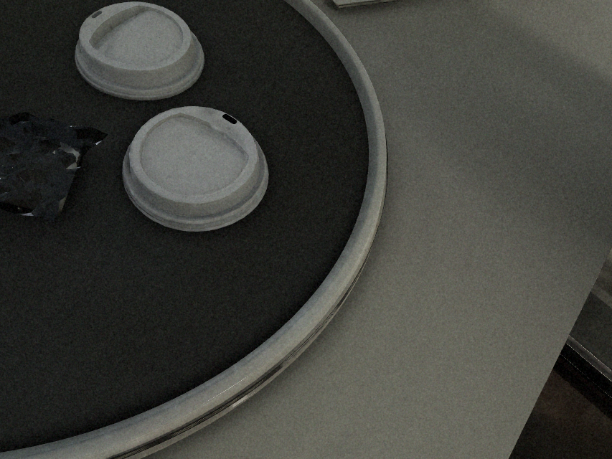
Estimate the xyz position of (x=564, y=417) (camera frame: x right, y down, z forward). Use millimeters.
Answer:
(783, 568, 1141)

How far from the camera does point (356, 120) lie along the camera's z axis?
297 millimetres

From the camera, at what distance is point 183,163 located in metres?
0.225

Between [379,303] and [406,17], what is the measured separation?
1.124ft

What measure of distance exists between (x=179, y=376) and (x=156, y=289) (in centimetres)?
4.8

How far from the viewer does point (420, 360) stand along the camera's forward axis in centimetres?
23.7

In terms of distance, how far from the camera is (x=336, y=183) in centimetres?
26.3

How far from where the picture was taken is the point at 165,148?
228 millimetres

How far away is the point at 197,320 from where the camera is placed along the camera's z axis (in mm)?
201

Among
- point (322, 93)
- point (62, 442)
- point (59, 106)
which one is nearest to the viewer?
point (62, 442)

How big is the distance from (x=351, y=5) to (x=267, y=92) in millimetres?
189

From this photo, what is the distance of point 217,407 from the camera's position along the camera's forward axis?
185mm

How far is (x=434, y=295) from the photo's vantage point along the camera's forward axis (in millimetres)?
261

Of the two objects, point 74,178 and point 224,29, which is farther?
point 224,29

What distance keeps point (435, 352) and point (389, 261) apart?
66 millimetres

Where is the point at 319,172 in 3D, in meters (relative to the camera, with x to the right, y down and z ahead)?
(0.010, -0.040, 0.264)

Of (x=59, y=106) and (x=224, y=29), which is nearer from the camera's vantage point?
(x=59, y=106)

